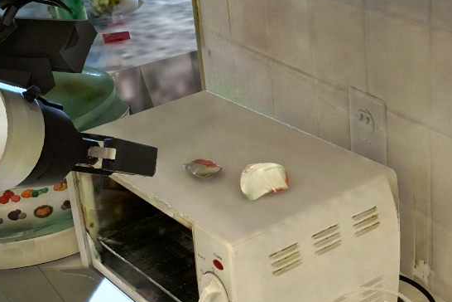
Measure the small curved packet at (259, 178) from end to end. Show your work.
Physical size ≈ 5.2 cm
Opposite edges: (240, 185), (286, 170)
Apparent size = √((286 - 240)² + (185 - 170)²) = 48 px
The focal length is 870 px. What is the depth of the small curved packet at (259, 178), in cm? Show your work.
Distance = focal length × physical size / apparent size = 870 × 5.2 / 48 = 94.2 cm
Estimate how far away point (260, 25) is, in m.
1.205
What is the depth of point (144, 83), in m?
2.731
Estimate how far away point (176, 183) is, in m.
0.932
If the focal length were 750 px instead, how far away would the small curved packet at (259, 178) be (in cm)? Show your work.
Distance = focal length × physical size / apparent size = 750 × 5.2 / 48 = 81.2 cm
